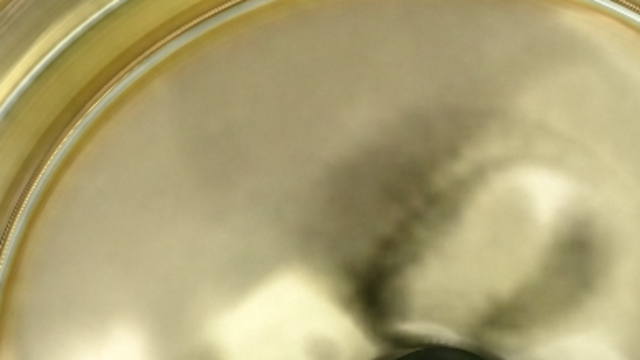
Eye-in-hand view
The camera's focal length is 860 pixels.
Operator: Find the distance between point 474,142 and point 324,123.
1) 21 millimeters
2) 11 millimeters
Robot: 1
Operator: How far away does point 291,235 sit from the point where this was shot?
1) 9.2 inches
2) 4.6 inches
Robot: 2
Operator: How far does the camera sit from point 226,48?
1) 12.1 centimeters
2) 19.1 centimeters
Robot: 1
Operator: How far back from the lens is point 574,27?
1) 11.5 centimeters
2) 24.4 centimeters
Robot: 1
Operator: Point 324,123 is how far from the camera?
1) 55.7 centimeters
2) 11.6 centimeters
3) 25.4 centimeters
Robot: 2
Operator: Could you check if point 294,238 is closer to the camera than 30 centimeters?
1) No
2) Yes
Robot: 2
